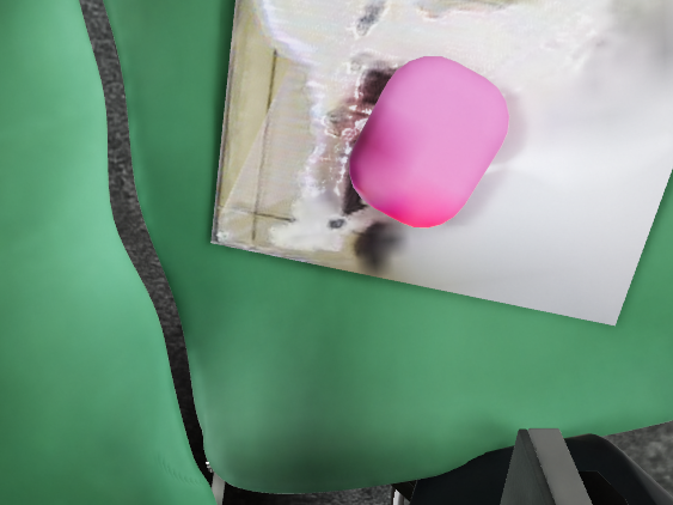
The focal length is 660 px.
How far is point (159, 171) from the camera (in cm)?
47.0
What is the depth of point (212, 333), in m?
0.509
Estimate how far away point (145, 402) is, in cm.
44.1
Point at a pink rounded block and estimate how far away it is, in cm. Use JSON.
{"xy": [411, 168], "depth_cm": 40.2}
